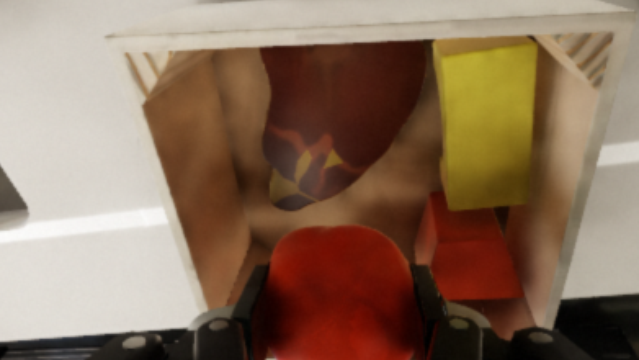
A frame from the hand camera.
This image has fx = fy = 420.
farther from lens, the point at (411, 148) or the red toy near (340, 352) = The point at (411, 148).
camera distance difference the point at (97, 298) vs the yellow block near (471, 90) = 12.4 centimeters.
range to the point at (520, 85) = 13.4 centimeters.
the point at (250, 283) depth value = 13.8 centimeters.
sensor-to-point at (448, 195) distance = 15.9 centimeters.
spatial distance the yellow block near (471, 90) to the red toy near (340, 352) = 9.2 centimeters.
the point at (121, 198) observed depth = 22.1 centimeters.
